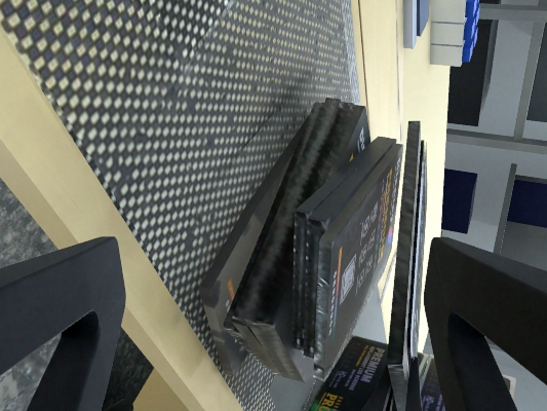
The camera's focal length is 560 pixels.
The dark grey packet at (x=363, y=216) lies at roughly 35.1cm from the camera.
Point (x=336, y=229) sits 30.5cm from the camera.
Relative to the camera, point (x=210, y=322) sits at a depth of 35.0cm.
Between point (x=321, y=279) and point (x=522, y=145), the more distant from the lens is point (x=522, y=145).
